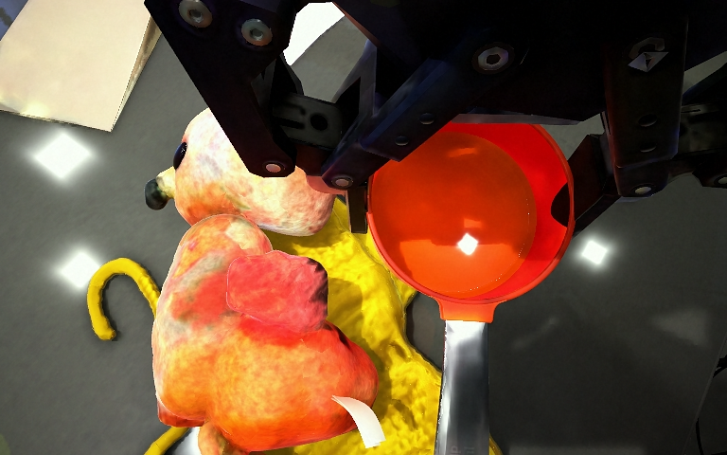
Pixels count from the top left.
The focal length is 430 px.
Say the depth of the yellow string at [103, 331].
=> 262 mm
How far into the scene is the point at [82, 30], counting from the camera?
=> 369 mm
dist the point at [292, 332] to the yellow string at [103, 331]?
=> 153 mm
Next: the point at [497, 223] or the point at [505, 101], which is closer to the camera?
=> the point at [505, 101]
